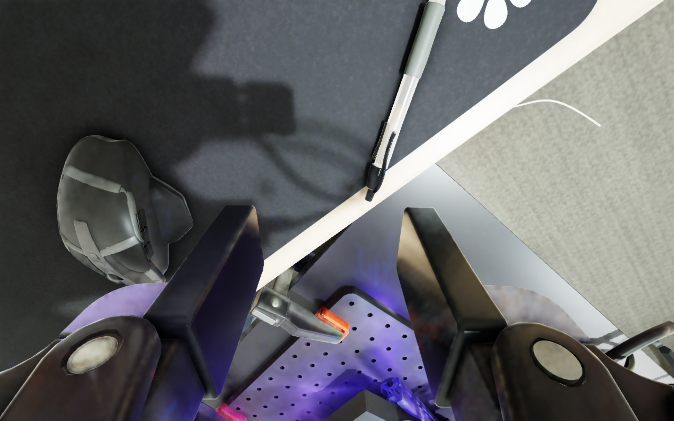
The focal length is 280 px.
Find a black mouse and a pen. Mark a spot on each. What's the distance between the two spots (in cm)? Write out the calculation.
Black mouse: at (109, 185), depth: about 18.0 cm
Pen: at (394, 123), depth: about 18.5 cm
Difference in the image plane: about 18.7 cm
Depth difference = 18.5 - 18.0 = 0.5 cm
Straight-line distance = sqrt(difference in the image plane^2 + depth difference^2) = sqrt(18.7^2 + 0.5^2) = 18.7 cm
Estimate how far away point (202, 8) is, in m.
0.167
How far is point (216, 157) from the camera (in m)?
0.206
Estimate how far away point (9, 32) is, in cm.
17.3
